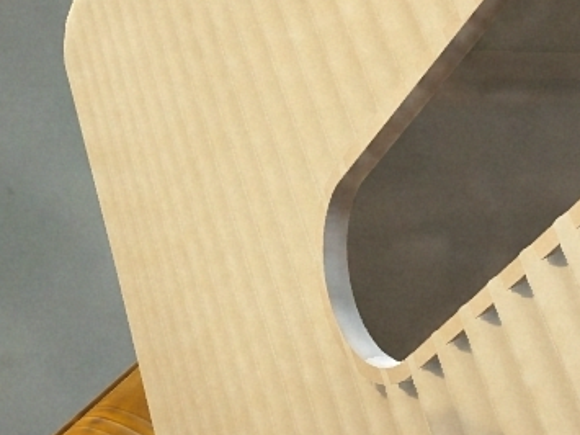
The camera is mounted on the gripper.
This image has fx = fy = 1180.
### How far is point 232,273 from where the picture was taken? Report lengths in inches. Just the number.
7.0

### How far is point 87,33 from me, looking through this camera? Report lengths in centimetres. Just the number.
23.4

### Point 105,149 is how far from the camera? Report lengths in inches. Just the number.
9.0

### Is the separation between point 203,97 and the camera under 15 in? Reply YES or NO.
YES

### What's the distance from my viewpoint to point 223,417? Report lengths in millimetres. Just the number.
186

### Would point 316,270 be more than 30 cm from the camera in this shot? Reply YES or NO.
NO

